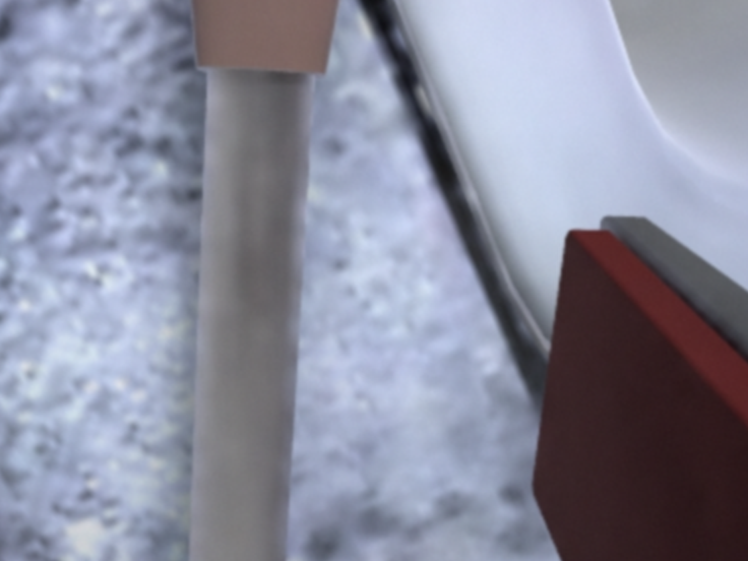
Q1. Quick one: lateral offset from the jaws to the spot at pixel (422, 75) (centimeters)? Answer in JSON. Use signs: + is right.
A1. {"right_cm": 2.2}

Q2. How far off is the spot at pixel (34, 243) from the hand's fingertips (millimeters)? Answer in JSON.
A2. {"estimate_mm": 82}

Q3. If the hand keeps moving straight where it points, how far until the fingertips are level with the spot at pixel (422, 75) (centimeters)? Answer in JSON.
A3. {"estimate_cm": 7.2}

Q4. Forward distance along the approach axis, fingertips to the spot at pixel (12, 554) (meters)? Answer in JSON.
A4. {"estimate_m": 0.067}

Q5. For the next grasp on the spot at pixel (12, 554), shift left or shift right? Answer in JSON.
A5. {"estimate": "left"}

